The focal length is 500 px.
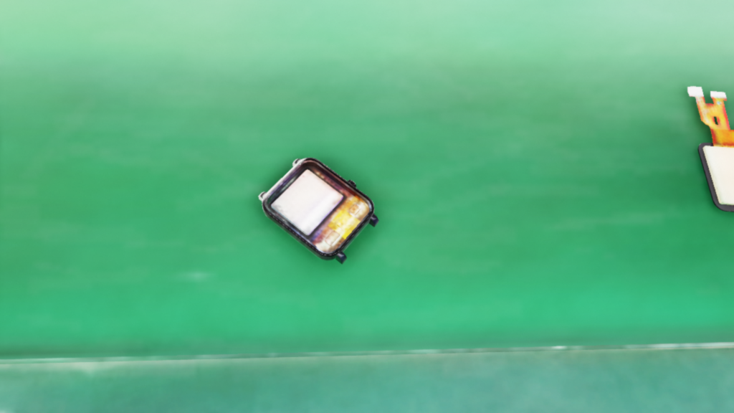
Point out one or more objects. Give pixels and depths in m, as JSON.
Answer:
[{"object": "black housing", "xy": [312, 216], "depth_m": 0.236}]

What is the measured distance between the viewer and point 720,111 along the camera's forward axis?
0.29m

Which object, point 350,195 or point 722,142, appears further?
point 722,142

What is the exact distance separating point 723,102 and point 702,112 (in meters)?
0.02

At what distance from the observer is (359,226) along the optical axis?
0.761ft

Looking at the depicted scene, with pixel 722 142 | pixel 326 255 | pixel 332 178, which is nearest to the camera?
pixel 326 255

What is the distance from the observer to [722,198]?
26.3 centimetres

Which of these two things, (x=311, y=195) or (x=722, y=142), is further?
(x=722, y=142)

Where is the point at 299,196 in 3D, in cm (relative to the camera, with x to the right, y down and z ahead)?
(-3.2, -0.5, 23.9)

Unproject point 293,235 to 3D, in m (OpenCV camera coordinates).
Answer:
(-0.034, 0.013, 0.230)

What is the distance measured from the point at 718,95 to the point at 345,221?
233 millimetres

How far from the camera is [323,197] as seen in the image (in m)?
0.24

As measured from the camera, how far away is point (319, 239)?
23.3 cm

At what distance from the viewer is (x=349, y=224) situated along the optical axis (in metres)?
0.24

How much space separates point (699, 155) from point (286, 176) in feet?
0.74

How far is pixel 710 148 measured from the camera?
277mm

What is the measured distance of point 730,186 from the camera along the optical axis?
10.52 inches
